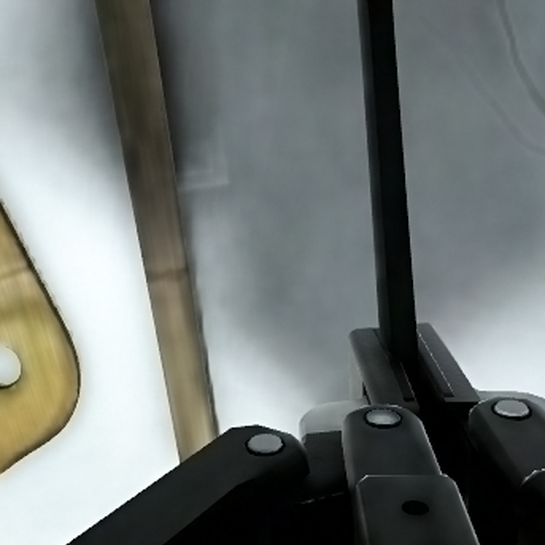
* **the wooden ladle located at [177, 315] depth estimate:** 12 inches.
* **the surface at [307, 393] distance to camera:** 13 inches.
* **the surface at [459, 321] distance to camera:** 13 inches.
